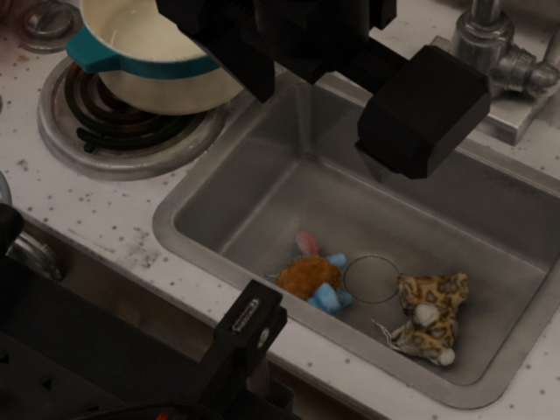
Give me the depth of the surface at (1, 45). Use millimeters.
877 mm
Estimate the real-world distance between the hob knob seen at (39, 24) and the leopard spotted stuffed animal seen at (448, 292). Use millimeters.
355 mm
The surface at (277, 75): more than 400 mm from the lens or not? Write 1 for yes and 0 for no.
1
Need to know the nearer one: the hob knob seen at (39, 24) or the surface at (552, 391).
the surface at (552, 391)
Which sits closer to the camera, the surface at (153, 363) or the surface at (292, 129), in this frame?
the surface at (153, 363)
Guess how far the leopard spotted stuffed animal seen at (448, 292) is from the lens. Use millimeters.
783 mm
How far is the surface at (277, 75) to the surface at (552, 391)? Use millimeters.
304 mm
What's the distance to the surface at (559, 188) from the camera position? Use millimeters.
780 mm
